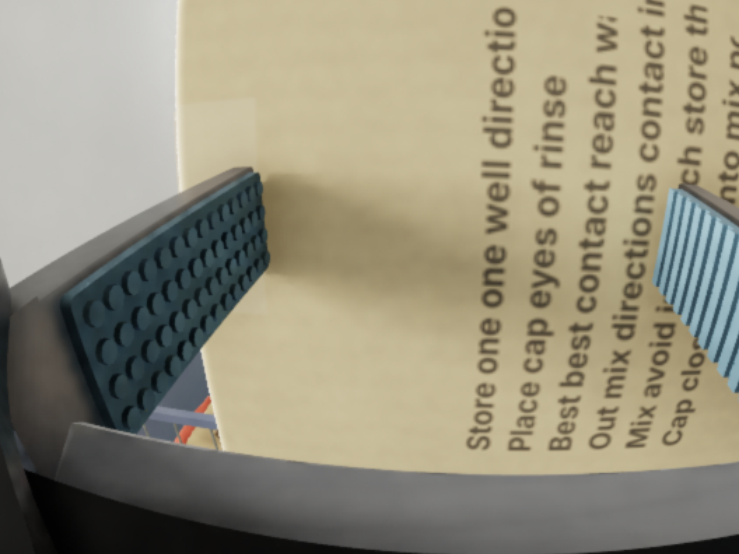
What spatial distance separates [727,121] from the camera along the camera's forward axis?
3.21 inches

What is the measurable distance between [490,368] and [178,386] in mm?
820

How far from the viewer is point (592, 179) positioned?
0.302ft

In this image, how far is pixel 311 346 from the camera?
0.115m

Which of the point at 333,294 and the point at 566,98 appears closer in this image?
the point at 566,98

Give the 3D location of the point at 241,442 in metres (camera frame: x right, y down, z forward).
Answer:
(-0.037, 0.046, 0.129)

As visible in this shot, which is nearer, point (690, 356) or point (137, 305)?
point (137, 305)

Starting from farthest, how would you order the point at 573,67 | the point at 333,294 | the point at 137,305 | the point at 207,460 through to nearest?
the point at 333,294 > the point at 573,67 > the point at 137,305 > the point at 207,460

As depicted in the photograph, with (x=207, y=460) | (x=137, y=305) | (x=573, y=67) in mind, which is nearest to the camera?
(x=207, y=460)

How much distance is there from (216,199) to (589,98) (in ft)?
0.246

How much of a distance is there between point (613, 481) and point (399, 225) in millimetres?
84

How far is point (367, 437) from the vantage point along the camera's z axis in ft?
0.398

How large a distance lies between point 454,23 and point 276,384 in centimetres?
9.4

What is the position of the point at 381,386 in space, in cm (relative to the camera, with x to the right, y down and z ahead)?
(0.3, 2.7, 11.6)

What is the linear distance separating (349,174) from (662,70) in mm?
71

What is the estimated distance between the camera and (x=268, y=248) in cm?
10.9

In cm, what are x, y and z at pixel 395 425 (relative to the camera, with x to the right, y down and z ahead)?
(0.6, 3.8, 11.9)

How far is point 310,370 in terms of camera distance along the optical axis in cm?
11.7

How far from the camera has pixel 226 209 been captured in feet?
0.276

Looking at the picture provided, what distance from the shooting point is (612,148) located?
8.9 centimetres

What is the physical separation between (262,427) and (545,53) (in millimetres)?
114

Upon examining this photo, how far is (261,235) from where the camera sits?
0.102 meters

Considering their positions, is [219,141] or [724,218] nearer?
[724,218]
